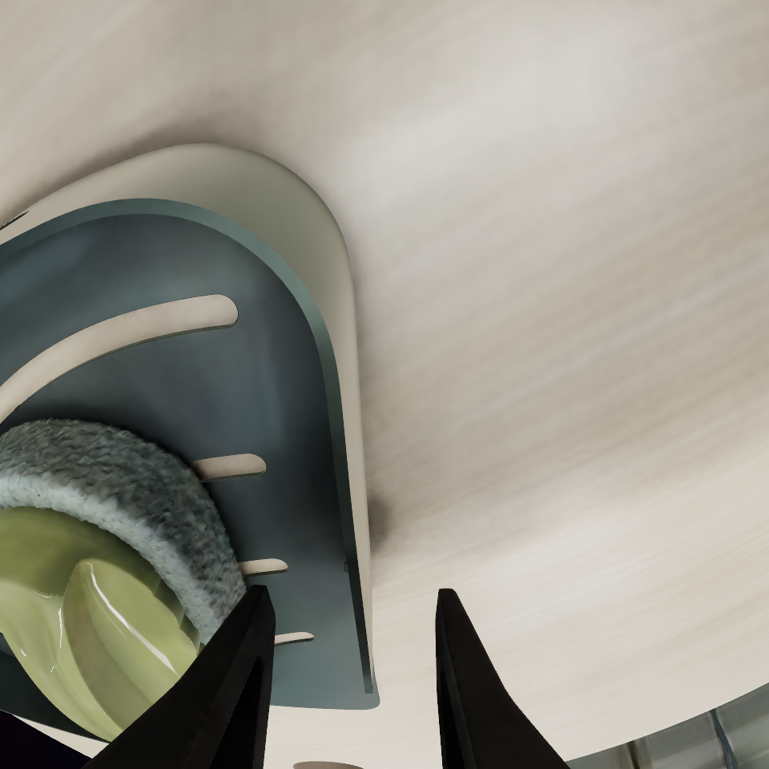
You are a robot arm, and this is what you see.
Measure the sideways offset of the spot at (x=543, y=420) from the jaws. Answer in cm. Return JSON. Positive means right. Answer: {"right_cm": 4.3}
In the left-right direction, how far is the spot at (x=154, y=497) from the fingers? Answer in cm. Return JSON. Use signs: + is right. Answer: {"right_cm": -4.4}
